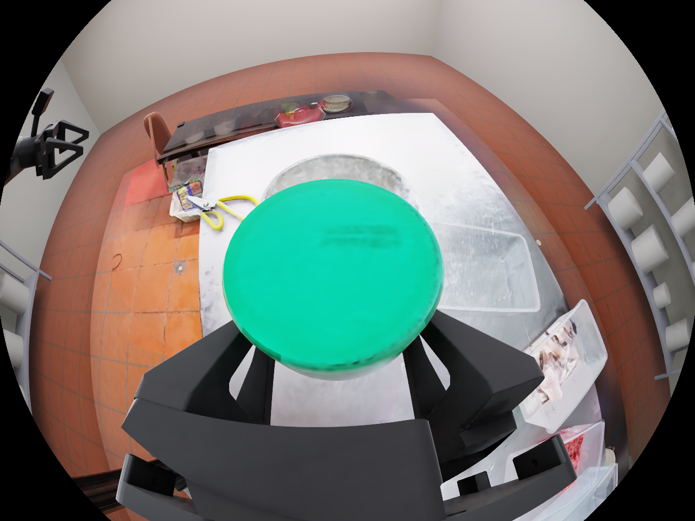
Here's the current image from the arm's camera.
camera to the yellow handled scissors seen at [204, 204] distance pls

Roughly 15.0 inches.

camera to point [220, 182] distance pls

Roughly 16.5 inches.

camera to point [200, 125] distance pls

Roughly 44.6 inches.

